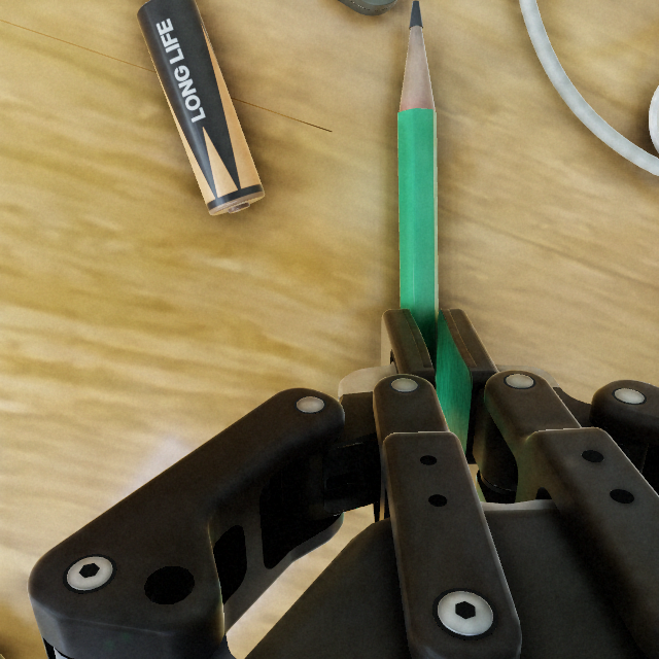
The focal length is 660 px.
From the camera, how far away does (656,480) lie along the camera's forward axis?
0.13 metres

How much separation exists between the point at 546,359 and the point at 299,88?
0.10 meters

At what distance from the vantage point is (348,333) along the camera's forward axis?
6.91 inches

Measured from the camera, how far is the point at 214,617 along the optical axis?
79mm

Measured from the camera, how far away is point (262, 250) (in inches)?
6.69

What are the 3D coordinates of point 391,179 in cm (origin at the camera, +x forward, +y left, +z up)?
(17.4, -1.6, 3.9)

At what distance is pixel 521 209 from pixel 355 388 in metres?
0.08

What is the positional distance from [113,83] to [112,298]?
52 millimetres

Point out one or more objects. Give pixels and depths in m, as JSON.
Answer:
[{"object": "green pencil", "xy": [411, 276], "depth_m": 0.164}, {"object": "battery", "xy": [177, 68], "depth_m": 0.149}]

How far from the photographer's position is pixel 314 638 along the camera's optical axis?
2.97 inches

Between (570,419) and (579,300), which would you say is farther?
(579,300)

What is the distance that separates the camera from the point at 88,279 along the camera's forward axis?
16.3 cm

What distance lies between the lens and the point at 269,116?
167 millimetres

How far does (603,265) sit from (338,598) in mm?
140

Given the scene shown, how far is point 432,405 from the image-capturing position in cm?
11.7

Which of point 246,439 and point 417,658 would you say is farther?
point 246,439

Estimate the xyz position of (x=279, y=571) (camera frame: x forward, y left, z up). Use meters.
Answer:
(0.114, 0.009, -0.042)

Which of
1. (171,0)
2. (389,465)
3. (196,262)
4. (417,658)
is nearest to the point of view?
(417,658)
